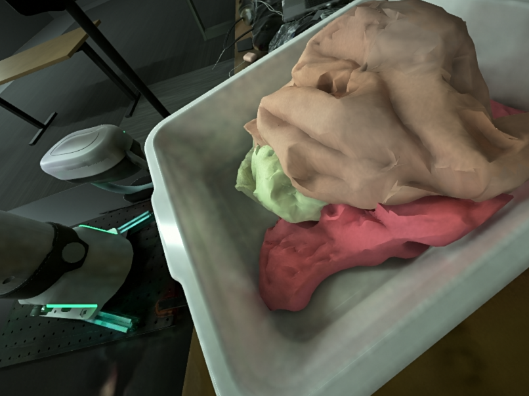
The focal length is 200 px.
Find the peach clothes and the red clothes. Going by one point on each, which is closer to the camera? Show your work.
Peach clothes: at (396, 77), depth ≈ 12.0 cm
Red clothes: at (342, 240), depth ≈ 17.1 cm
Compare the depths: 12.0 < 17.1
Closer to the camera: peach clothes
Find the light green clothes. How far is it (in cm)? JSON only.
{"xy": [272, 179], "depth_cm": 16.5}
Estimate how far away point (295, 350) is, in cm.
14.4
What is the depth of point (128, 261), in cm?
42.1
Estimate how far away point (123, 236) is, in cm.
46.8
